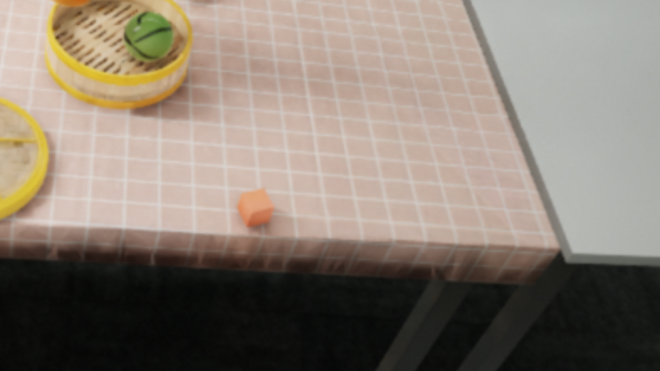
### Compute the depth of the orange cube @ (252, 203) in camera coordinates. (Unit: m) Format: JSON
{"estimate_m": 1.3}

### distance from camera to the green toy watermelon @ (138, 36)? (Unit: m) Format: JSON
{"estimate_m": 1.4}

### Would a 0.02 m slot accommodate the orange cube @ (252, 203) widthwise? Format: JSON
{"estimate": false}

